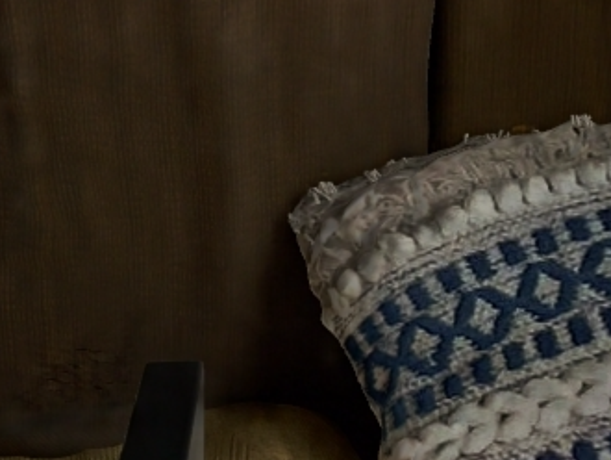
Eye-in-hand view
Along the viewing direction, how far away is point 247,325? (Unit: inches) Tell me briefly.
Somewhere near 35.6 inches.
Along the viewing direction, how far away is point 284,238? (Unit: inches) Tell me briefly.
Somewhere near 34.8 inches.
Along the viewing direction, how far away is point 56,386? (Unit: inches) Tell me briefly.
Somewhere near 36.1 inches.
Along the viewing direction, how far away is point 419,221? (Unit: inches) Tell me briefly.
Somewhere near 31.5 inches.
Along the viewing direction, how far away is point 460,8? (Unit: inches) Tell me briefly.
Somewhere near 32.5 inches.
